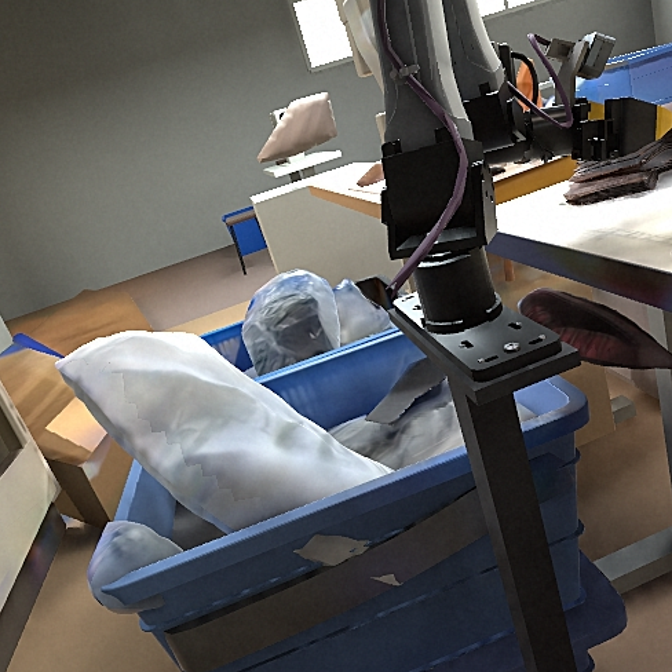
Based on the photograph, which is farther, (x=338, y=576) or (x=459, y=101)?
(x=338, y=576)

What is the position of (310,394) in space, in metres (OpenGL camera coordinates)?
(-0.045, -0.103, -0.997)

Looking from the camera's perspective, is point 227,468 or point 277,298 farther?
point 277,298

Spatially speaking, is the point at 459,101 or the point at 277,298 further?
the point at 277,298

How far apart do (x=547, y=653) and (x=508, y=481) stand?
21.6 centimetres

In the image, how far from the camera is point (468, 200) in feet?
1.356

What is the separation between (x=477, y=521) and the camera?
2.203 ft

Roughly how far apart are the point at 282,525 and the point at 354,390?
42.0 cm

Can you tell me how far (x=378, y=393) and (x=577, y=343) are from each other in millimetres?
473

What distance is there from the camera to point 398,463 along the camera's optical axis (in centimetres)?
82.9

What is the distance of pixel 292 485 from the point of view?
2.136 feet

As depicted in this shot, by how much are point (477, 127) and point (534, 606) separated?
0.482 metres

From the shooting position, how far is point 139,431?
649 millimetres

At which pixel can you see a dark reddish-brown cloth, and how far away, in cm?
(574,327), 60.0 cm

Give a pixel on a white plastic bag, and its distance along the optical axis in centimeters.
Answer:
[210,441], 65.4 centimeters

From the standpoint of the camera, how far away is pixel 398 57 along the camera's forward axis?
1.360 feet

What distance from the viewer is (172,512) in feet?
2.855

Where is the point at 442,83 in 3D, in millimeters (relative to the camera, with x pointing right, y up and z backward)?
(81, 193, -411)

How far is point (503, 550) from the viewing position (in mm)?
542
